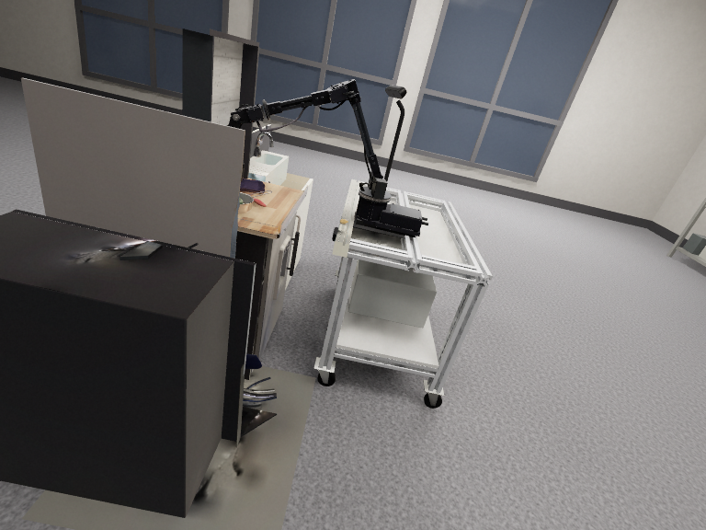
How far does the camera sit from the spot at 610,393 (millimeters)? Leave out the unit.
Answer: 1467
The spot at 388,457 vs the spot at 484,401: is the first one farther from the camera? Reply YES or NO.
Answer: NO
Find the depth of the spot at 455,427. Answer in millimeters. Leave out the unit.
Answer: 1151
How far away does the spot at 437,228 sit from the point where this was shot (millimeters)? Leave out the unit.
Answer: 1310
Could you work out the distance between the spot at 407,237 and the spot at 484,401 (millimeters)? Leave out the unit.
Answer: 659
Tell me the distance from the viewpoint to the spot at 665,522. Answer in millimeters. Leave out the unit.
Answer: 1017
